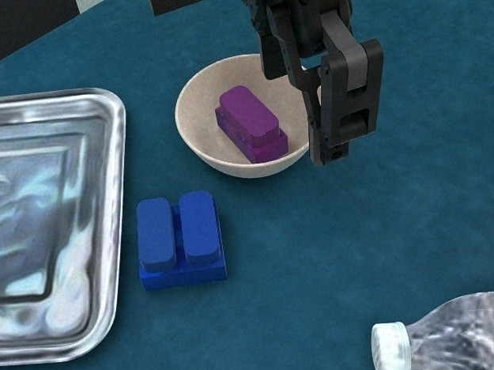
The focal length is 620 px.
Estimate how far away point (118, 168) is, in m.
0.512
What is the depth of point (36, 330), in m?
0.456
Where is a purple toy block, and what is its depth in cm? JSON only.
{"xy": [256, 120], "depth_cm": 48.2}
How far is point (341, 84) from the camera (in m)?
0.278
